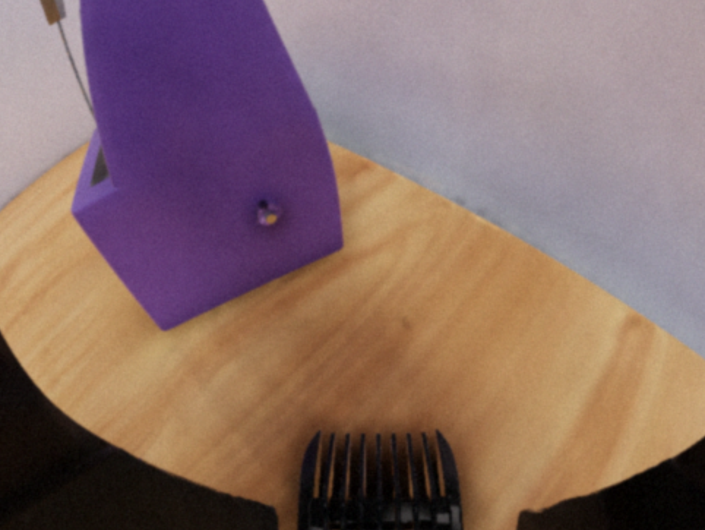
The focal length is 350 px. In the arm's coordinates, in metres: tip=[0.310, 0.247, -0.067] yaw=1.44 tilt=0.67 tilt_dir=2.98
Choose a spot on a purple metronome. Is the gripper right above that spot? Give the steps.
Purple metronome: at (239, 180)
Where the gripper would land: (396, 512)
Gap right in the picture: about -0.056 m
Gap up in the picture: about 0.096 m
Picture right, in the arm's axes = (cos(yaw), sin(yaw)) = (cos(1.44), sin(1.44)) = (0.130, 0.991)
Picture up, in the arm's axes = (-sin(yaw), cos(yaw)) = (-0.991, 0.130)
Move = gap right * picture right + gap up * picture up = -0.056 * (0.130, 0.991) + 0.096 * (-0.991, 0.130) = (-0.102, -0.043) m
Goal = tip + move = (0.310, 0.247) + (-0.102, -0.043) = (0.208, 0.204) m
Length of the move = sqrt((-0.102)^2 + (-0.043)^2) = 0.111 m
Lined up (within 0.02 m)? 0.111 >= 0.02, so no
